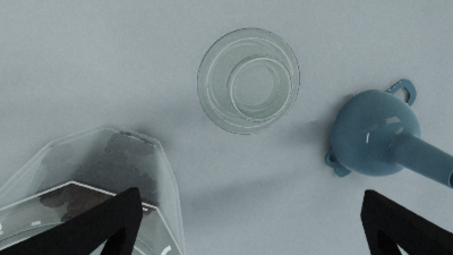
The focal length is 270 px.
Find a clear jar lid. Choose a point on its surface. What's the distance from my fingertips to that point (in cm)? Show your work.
Where the fingertips would meet: at (250, 201), depth ≈ 11.1 cm
Clear jar lid: at (263, 74), depth ≈ 21.9 cm
Ahead = object depth - fingertip depth = 21.9 - 11.1 = 10.8 cm
Right of the fingertips ≈ 1.1 cm
Down from the fingertips ≈ -6.3 cm
Total distance = sqrt(ahead^2 + right^2 + down^2) = sqrt(10.8^2 + 1.1^2 + (-6.3)^2) = 12.6 cm
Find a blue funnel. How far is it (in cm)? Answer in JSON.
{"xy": [362, 146], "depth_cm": 27.9}
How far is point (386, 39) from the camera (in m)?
0.302
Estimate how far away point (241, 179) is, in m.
0.293
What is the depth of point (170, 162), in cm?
26.5
